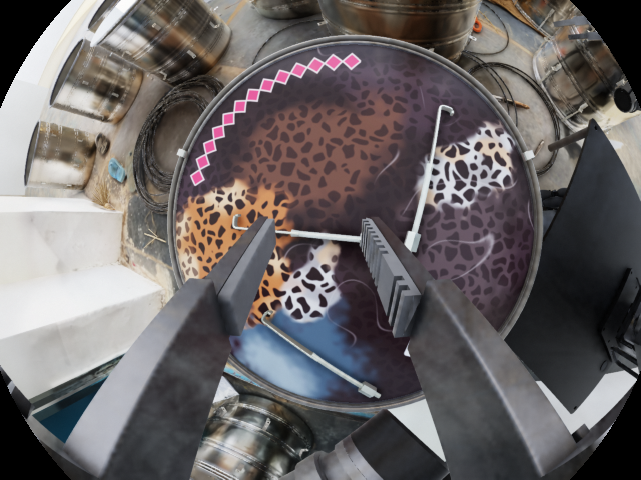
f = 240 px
Less than 100 mm from the camera: is that where the white rod @ x=413, y=242 is? Yes or no? -> No
Less than 200 mm from the camera: is that where the surface at x=375, y=448 is? Yes or no? -> Yes
Less than 200 mm from the camera: is that where the steel drum @ x=179, y=28 is? Yes or no? -> No
Less than 110 mm from the camera: is that where the surface at x=212, y=217 is? Yes or no? -> No
Less than 270 mm from the camera: is that where the surface at x=331, y=249 is? Yes or no? -> Yes
Less than 10 mm from the camera: is that where the surface at x=485, y=343 is? Yes or no? -> No
What is the distance between the camera and the surface at x=65, y=159? Report lengths in mm. Use a full sentence. -> The distance from the camera to the surface at x=65, y=159 comes out to 749 mm.
What is the depth value of the surface at x=299, y=263? Report lengths in mm. Use a full sentence. -> The z-distance from the camera to the surface at x=299, y=263 is 221 mm.
